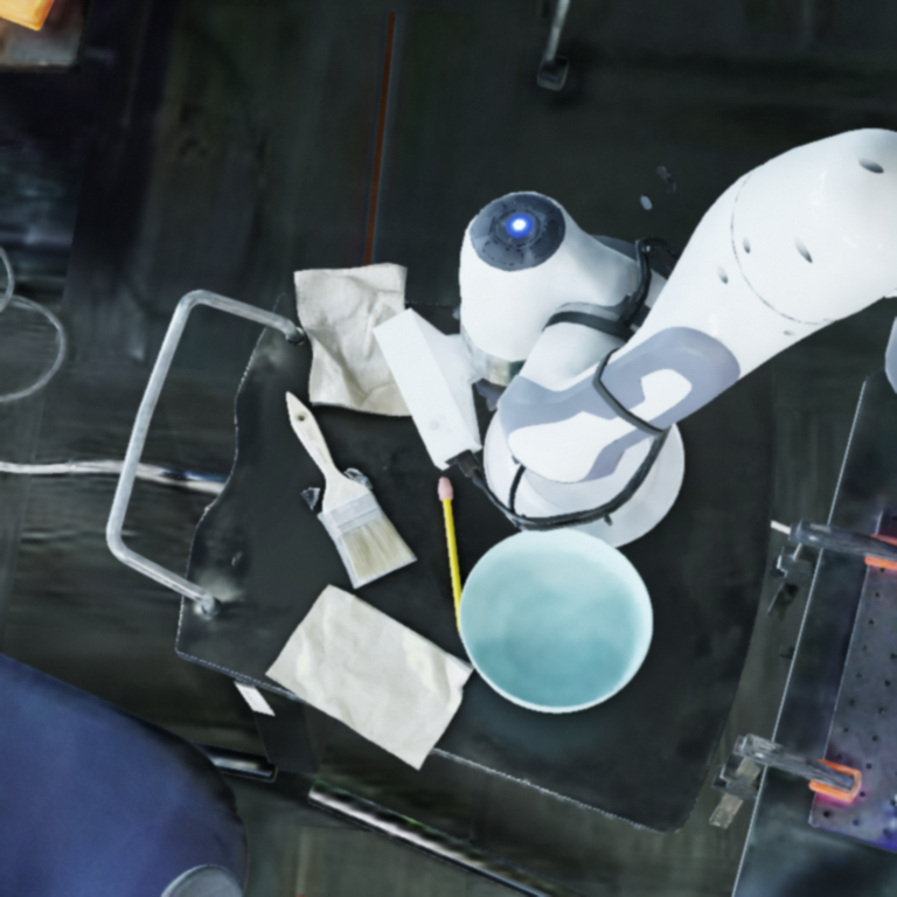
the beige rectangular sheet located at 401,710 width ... 10 cm
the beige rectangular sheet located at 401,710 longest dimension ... 16 cm
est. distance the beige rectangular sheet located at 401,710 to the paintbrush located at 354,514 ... 19 cm
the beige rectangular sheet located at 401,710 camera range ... 182 cm
